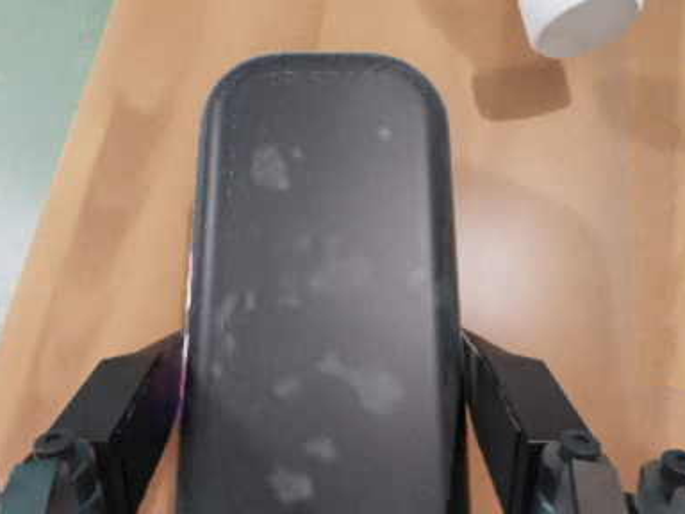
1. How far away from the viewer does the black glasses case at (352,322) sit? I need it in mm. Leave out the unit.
127
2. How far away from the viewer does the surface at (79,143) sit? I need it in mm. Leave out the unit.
190
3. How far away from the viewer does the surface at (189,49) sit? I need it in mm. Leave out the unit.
200
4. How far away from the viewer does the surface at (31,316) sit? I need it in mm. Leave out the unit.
174
